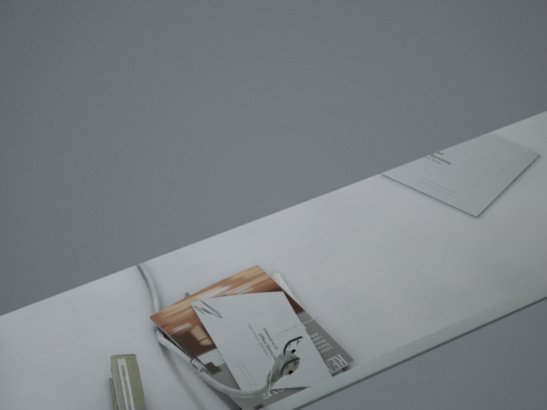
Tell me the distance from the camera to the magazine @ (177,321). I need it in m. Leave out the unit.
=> 2.76
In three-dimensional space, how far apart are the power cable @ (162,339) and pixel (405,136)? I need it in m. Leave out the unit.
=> 0.60
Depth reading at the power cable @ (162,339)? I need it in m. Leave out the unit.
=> 2.72
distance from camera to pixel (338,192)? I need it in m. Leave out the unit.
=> 3.09
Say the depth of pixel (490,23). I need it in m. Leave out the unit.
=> 2.29
